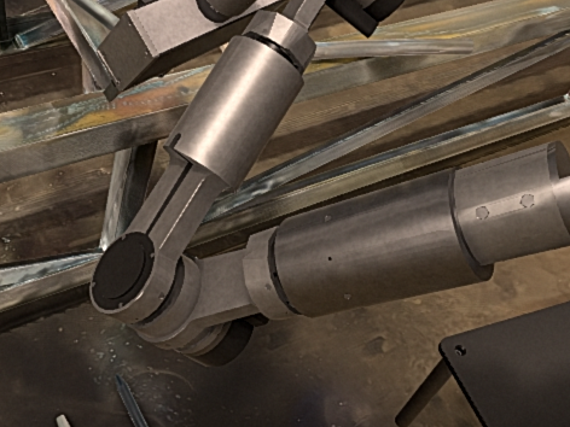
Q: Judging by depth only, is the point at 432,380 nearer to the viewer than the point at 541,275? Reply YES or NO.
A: YES
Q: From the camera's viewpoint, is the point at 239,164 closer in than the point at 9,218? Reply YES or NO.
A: YES
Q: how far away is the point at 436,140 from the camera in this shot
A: Roughly 1.417 meters
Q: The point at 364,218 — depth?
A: Roughly 0.426 meters
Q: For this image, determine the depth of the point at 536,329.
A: Roughly 0.837 meters
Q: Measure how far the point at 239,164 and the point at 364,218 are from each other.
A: Roughly 0.111 meters
